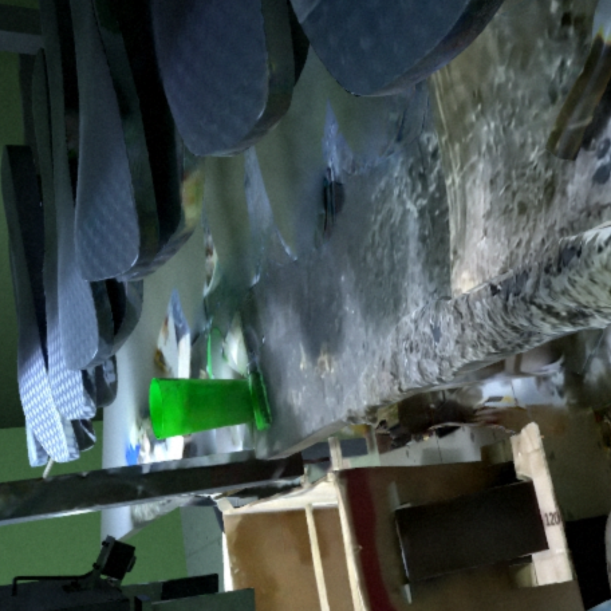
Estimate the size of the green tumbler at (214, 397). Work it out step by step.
Physical size ≈ 12.3 cm
Endpoints: (150, 410), (250, 391)
Apparent size = sqrt((250 - 150)^2 + (410 - 391)^2) = 102 px
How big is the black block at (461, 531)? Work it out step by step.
Physical size ≈ 15.2 cm
Endpoints: (400, 546), (541, 514)
Apparent size = sqrt((541 - 400)^2 + (546 - 514)^2) = 145 px
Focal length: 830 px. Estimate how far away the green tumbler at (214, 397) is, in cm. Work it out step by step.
Depth = focal length * physical size / apparent size = 830 * 12.3 / 102 = 100.1 cm
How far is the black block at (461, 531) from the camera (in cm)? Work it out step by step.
Depth = focal length * physical size / apparent size = 830 * 15.2 / 145 = 87.0 cm
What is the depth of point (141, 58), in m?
0.374
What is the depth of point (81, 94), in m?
0.389
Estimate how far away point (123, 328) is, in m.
0.430
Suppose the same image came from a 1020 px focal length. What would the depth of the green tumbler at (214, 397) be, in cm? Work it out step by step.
Depth = focal length * physical size / apparent size = 1020 * 12.3 / 102 = 123.0 cm
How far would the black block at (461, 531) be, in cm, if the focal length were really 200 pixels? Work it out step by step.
Depth = focal length * physical size / apparent size = 200 * 15.2 / 145 = 21.0 cm
